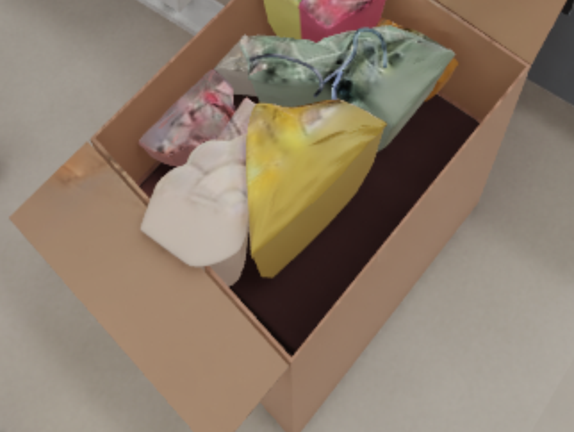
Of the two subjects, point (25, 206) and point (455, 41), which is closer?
point (25, 206)

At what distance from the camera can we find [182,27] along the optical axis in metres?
1.654

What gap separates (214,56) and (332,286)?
1.088 feet

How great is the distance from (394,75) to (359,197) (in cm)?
17.3

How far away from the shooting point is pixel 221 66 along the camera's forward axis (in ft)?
4.075

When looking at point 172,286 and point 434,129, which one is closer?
point 172,286

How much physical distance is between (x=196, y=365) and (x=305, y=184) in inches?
8.68

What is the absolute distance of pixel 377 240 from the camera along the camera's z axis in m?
1.223

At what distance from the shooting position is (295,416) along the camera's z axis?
1259 mm

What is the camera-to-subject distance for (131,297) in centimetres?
104.9

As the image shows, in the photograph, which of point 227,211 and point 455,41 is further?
point 455,41

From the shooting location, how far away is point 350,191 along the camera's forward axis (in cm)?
118.8

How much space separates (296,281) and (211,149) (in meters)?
0.207

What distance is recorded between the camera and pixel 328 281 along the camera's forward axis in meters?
1.202

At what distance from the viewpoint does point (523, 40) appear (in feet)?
3.821

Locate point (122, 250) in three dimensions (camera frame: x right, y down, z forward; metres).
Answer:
(-0.178, 0.037, 1.071)

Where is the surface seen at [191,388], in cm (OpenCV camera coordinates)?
(-9.6, 17.3, 101.0)
